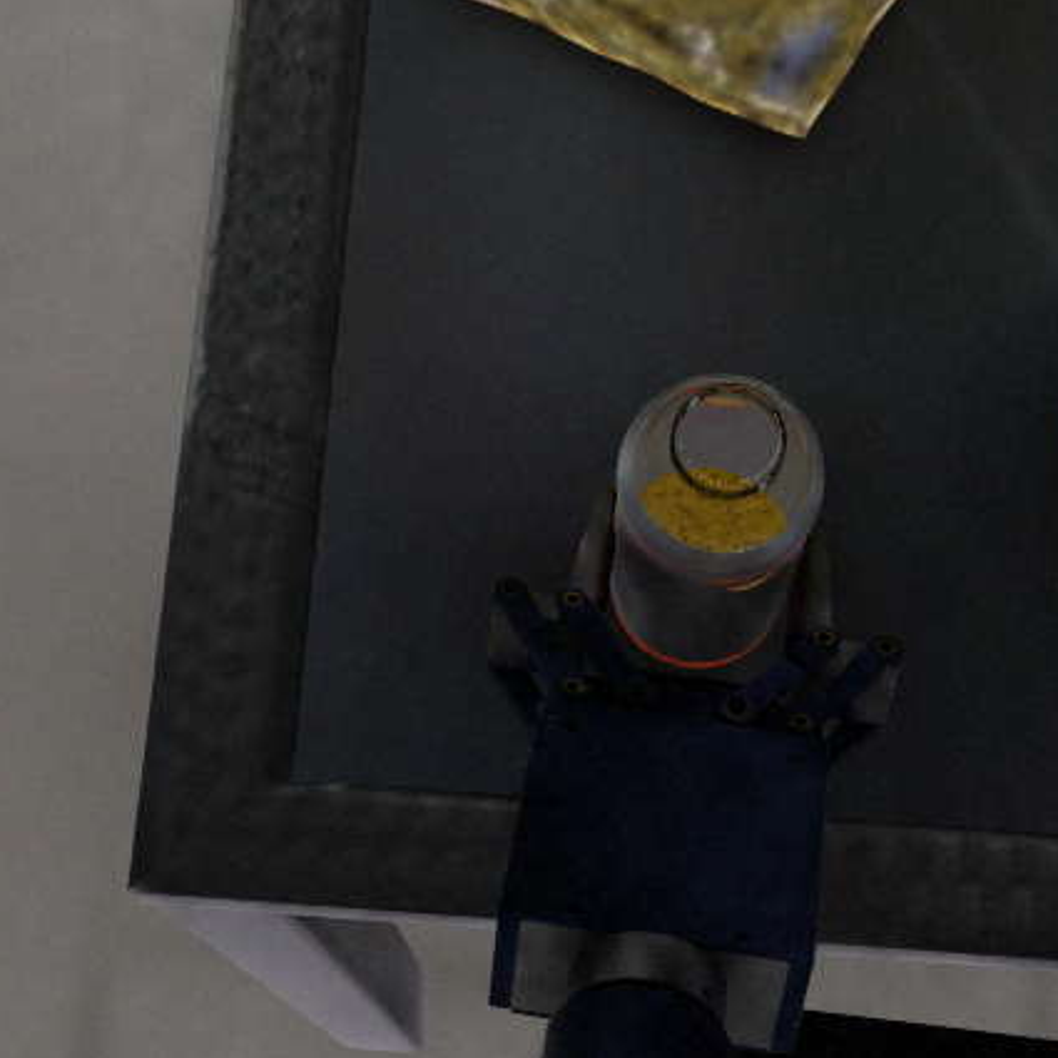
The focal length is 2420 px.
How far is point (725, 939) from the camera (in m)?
0.62
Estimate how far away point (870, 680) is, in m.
0.70
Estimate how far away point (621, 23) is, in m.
0.88
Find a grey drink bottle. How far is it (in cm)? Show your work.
Position in the image: (693, 546)
Edges: (615, 514), (811, 527)
Apparent size = sqrt((811 - 615)**2 + (527 - 514)**2) = 196 px
Actual size ~ 5.9 cm
Distance = focal length * actual size / apparent size = 2420 * 5.9 / 196 = 72.8 cm
